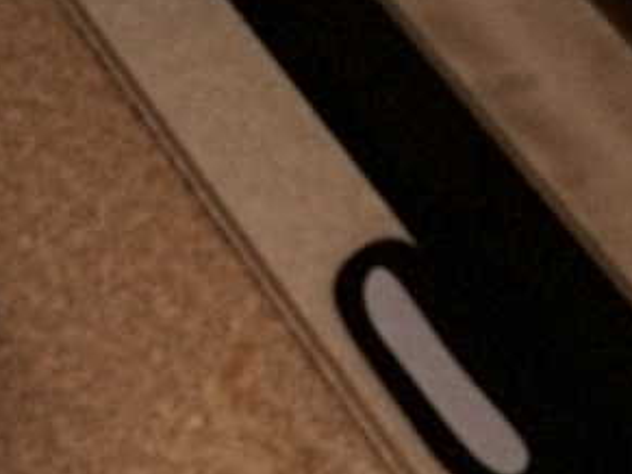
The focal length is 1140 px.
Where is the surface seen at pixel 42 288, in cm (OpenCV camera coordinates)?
(-32.7, 6.3, 141.6)

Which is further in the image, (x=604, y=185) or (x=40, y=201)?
(x=40, y=201)

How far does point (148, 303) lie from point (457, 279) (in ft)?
1.866

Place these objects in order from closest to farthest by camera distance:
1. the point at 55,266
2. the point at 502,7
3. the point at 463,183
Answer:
the point at 502,7 → the point at 463,183 → the point at 55,266

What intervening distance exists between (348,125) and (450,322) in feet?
0.722

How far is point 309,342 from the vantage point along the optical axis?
100.7 cm

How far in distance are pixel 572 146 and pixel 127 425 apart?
94.4 centimetres

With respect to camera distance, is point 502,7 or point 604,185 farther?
point 502,7

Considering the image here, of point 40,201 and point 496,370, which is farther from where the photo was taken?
point 40,201

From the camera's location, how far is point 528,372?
2.770 ft

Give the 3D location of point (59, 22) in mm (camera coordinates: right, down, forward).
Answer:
(-337, -282, 1578)

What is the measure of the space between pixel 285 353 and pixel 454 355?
0.520m

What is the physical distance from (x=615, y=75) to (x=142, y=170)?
103.5 centimetres

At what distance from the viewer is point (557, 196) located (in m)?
0.476

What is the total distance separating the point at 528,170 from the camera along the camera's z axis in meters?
0.489

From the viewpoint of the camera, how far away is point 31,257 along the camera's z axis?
1.435 m

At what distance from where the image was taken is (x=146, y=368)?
53.47 inches

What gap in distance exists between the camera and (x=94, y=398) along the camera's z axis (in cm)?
134.9

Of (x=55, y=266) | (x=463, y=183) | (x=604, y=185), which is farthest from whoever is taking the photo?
(x=55, y=266)

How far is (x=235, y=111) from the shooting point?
997mm

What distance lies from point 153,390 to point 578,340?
687mm

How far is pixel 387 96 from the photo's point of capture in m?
0.864

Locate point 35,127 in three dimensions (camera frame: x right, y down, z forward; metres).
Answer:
(-0.355, -0.138, 1.513)
